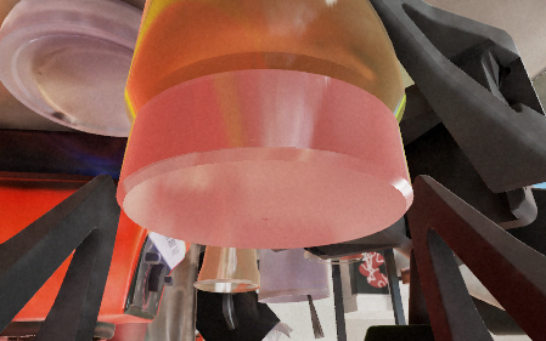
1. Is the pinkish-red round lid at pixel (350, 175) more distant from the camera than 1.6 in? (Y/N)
Y
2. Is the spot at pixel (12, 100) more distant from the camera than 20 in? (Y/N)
N
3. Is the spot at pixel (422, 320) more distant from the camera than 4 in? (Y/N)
Y
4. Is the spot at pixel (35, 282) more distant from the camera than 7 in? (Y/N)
N
